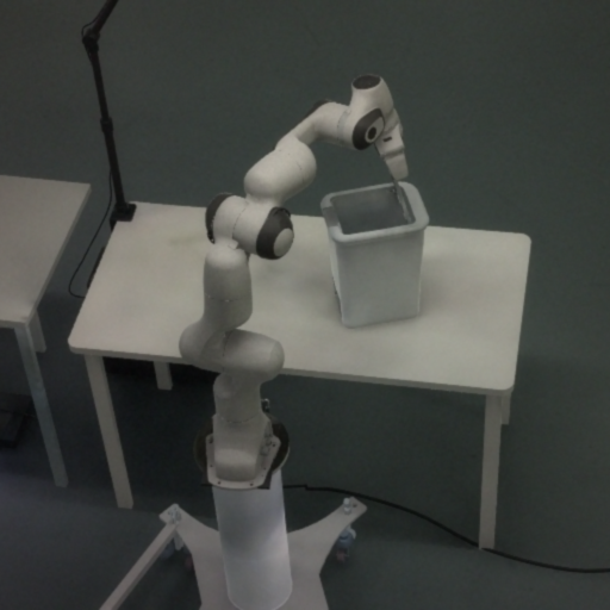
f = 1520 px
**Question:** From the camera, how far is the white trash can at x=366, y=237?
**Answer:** 12.6 feet.

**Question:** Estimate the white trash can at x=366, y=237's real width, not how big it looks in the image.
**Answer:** 0.8 feet.

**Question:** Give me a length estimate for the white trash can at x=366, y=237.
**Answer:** 1.2 feet.

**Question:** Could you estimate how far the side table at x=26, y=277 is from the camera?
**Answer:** 14.1 feet.

